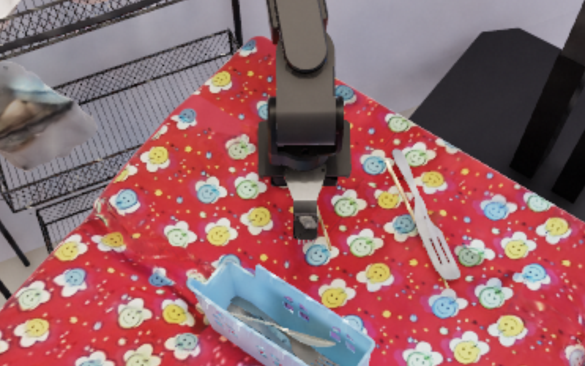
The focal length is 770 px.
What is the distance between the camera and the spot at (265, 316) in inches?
34.8
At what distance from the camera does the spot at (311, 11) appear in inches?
29.1
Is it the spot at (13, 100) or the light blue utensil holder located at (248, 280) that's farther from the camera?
spot at (13, 100)
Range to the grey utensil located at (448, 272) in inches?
36.1
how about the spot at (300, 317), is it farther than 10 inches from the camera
Yes
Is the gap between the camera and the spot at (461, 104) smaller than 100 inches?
Yes
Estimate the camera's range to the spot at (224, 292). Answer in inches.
35.4
